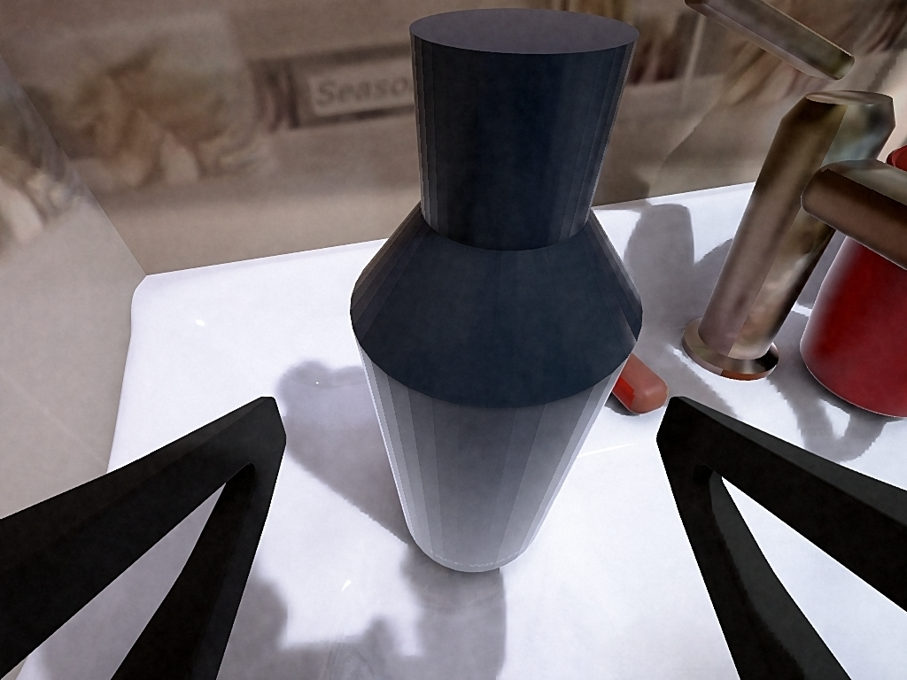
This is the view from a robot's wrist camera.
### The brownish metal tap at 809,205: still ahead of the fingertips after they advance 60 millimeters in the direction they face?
Yes

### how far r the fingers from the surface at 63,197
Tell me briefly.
It's 203 millimeters.

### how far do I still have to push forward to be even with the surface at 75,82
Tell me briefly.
Estimated 122 millimeters.

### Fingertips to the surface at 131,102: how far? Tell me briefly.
The surface at 131,102 is 198 millimeters away.

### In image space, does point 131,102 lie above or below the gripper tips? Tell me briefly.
In the picture, point 131,102 is above the gripper tips.

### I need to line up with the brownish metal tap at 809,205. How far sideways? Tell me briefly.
Something like 132 millimeters right.

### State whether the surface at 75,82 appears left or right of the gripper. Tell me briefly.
Left, judging by the image.

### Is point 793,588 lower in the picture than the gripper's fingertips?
Yes.

